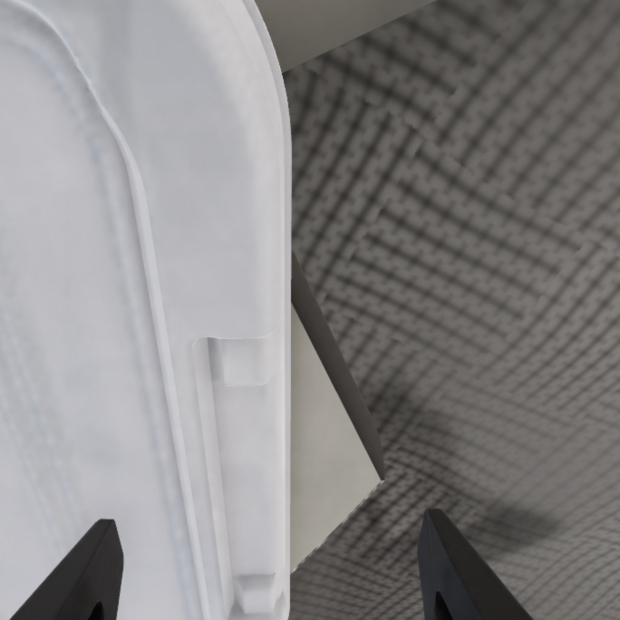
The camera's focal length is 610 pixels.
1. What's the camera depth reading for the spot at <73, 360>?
4.3 in
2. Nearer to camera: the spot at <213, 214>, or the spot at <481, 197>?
The spot at <213, 214>
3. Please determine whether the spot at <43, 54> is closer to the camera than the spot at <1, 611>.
Yes
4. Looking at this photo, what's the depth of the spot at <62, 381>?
4.4 in
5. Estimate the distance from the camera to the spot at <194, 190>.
3.2 in
